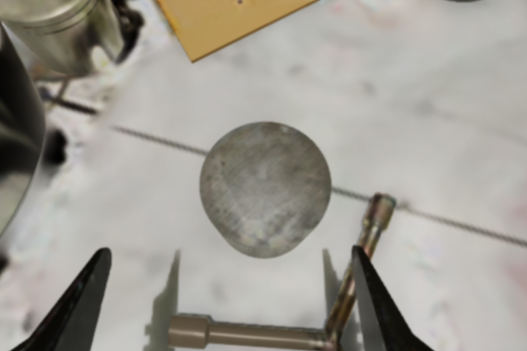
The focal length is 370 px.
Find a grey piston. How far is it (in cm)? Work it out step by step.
Location: (280, 190)
Endpoints: (218, 140), (311, 232)
Size in pixels = sqrt((311 - 218)^2 + (232 - 140)^2) = 131 px
Real size: about 5.4 cm
Distance from the camera = focal length * real size / size in pixels = 370 * 5.4 / 131 = 15.3 cm
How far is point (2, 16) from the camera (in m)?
0.183
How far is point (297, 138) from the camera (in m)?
0.155
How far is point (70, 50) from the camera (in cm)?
20.6
